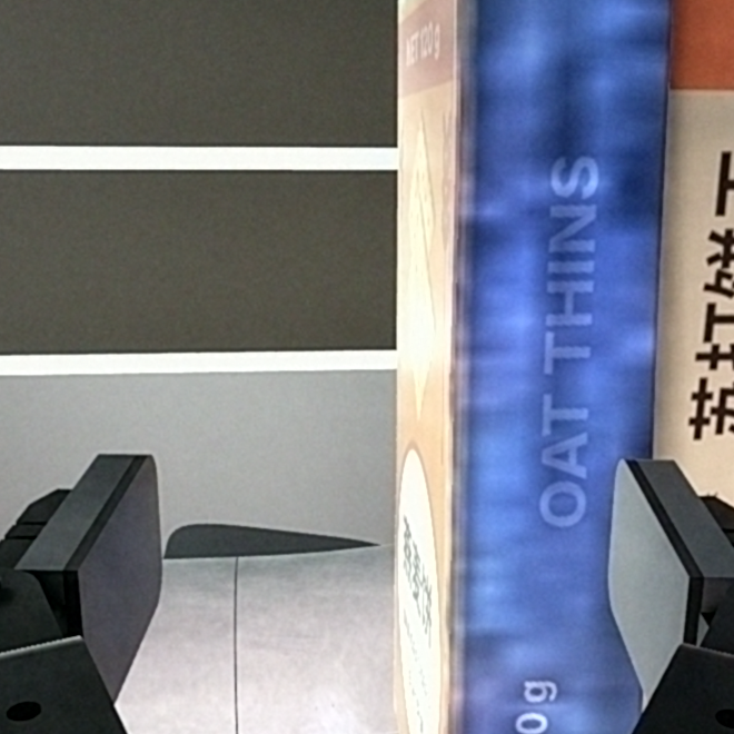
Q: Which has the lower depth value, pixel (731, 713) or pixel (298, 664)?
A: pixel (731, 713)
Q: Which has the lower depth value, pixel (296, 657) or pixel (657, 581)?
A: pixel (657, 581)
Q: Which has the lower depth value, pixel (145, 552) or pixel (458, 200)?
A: pixel (145, 552)
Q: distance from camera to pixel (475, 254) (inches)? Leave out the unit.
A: 8.1
